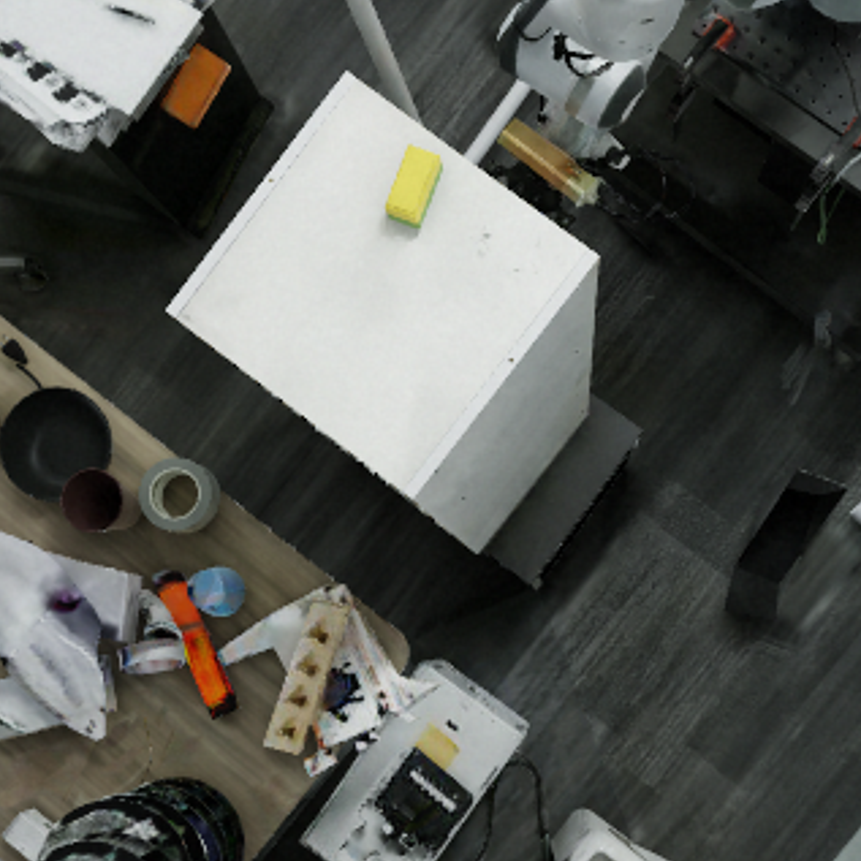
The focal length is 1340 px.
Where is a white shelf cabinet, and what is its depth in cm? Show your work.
Location: (449, 373)
Edges: (321, 434), (507, 187)
Apparent size = √((507 − 321)² + (434 − 187)²) = 309 px
Actual size ≈ 29.9 cm
Distance = focal length × actual size / apparent size = 1340 × 29.9 / 309 = 129.7 cm
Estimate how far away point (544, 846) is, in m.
2.653
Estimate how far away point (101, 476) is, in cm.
192.6
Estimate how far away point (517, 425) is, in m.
1.582
